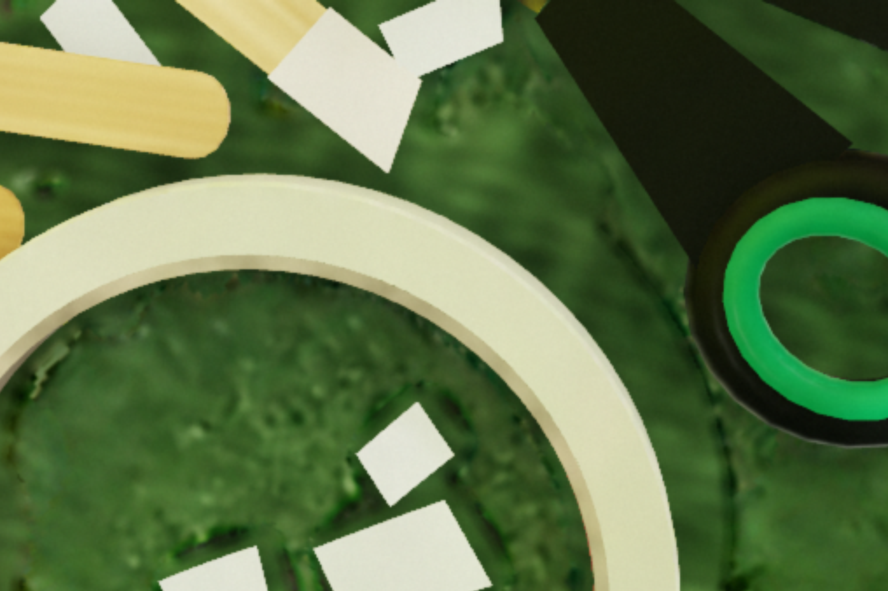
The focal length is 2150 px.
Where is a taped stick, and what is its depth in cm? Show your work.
Location: (291, 42)
Endpoints: (281, 87), (338, 15)
Size in the image = √((338 - 281)² + (87 - 15)²) = 92 px
Actual size ≈ 1.0 cm
Depth = focal length · actual size / size in the image = 2150 · 1.0 / 92 = 23.4 cm
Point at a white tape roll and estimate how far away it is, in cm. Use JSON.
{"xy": [381, 238], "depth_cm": 23.5}
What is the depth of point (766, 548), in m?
0.252
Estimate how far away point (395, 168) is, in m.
0.244
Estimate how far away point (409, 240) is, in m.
0.235
